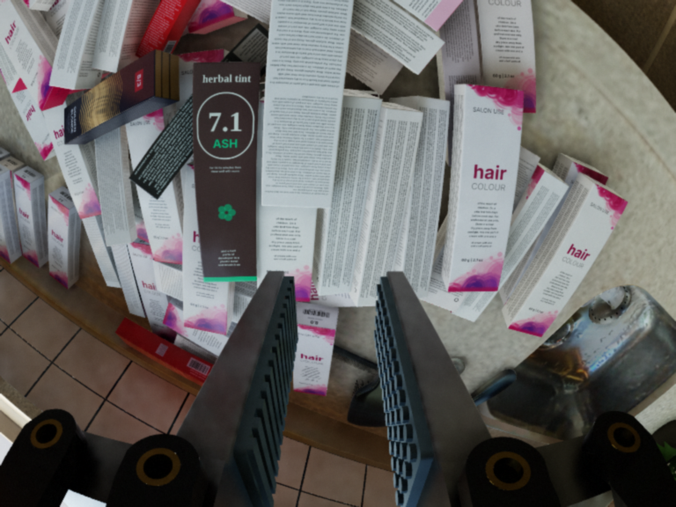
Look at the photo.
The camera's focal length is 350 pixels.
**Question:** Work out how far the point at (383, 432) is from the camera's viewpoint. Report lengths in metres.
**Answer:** Approximately 0.541 metres.

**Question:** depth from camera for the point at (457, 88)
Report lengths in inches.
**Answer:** Approximately 8.9 inches.

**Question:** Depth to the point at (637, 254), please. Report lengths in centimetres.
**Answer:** Approximately 31.0 centimetres.

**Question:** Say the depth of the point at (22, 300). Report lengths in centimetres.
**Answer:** Approximately 40.8 centimetres.

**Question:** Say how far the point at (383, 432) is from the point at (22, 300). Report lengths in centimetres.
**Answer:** Approximately 65.1 centimetres.

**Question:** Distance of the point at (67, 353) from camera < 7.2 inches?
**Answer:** No.

